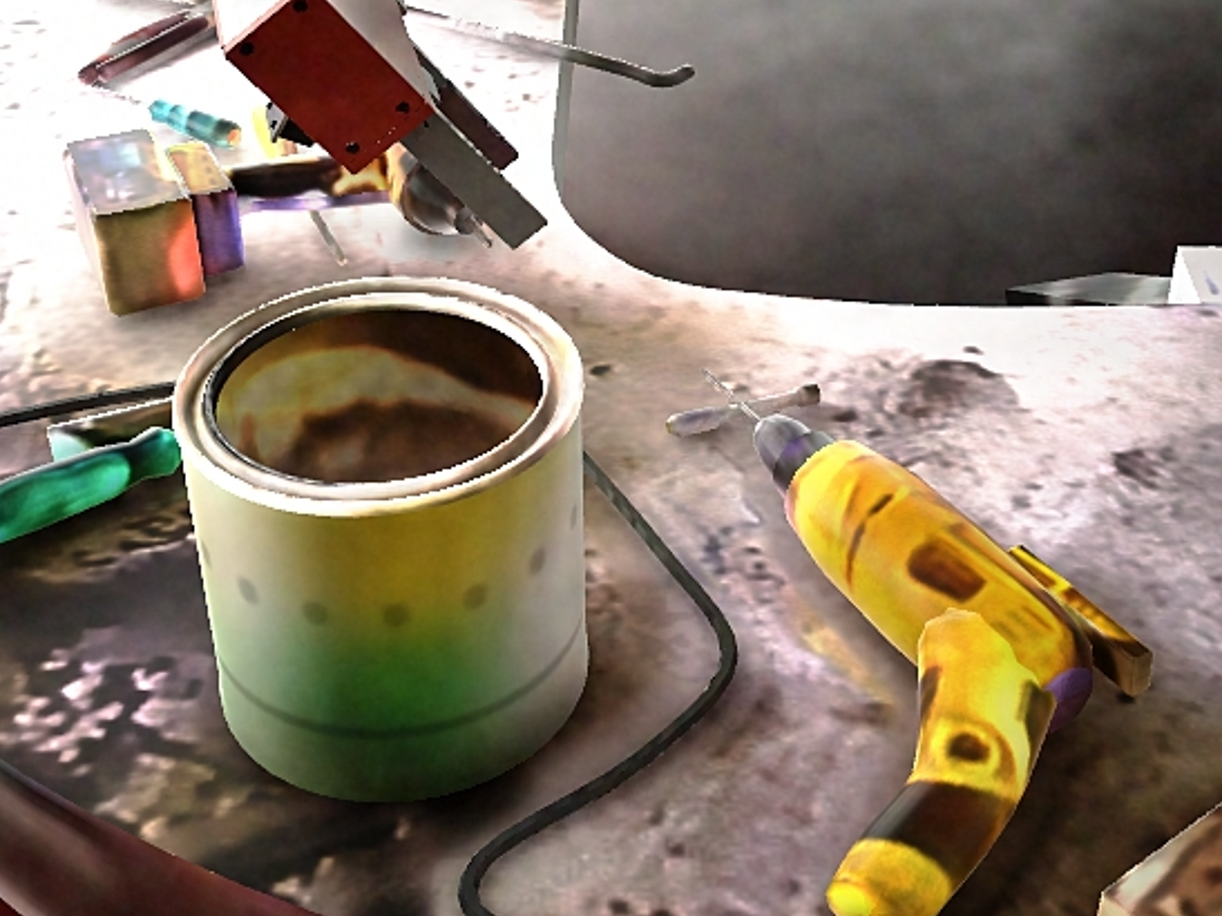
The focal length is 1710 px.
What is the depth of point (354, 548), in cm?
62.7
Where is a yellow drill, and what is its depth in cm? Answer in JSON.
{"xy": [1026, 655], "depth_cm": 69.2}
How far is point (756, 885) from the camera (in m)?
0.662
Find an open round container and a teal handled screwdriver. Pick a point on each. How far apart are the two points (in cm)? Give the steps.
Open round container: at (394, 526), depth ≈ 62.3 cm
Teal handled screwdriver: at (211, 132), depth ≈ 118.3 cm
Difference in the image plane ≈ 28.5 cm
Depth difference = 118.3 - 62.3 = 56.0 cm
Straight-line distance = √(difference in the image plane² + depth difference²) = √(28.5² + 56.0²) = 62.8 cm
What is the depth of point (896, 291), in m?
2.055
